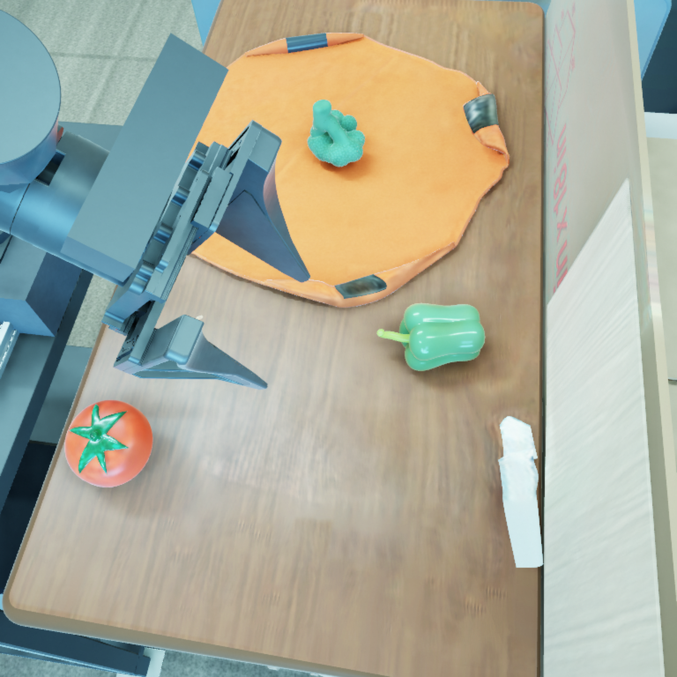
Is the green broccoli located at <330, 127> less than 10 inches out from the lens? Reply YES or NO.
=> NO
Is the green bell pepper located at <427, 329> less than 10 inches out from the lens? Reply YES or NO.
=> NO
Is the red tomato located at <105, 457> less than 31 inches out from the lens? Reply YES or NO.
=> YES
Is point <293, 436> less than 10 inches out from the lens? Reply YES or NO.
=> NO
Is point <653, 509> less than 6 inches out from the lens? Reply YES or NO.
=> NO
Is point <177, 140> less than 20 inches out from the lens? Reply YES or NO.
=> YES
How far is the red tomato located at <105, 457> away from the green bell pepper located at <427, 329>? Use a full sentence.
=> A string stretched from the red tomato located at <105, 457> to the green bell pepper located at <427, 329> would measure 9.2 inches.
Which of point <470, 183> and point <165, 474> is at the front, depth-wise? Use a full sentence.
=> Comparing how far point <470, 183> and point <165, 474> are from the camera, the nearer is point <165, 474>.
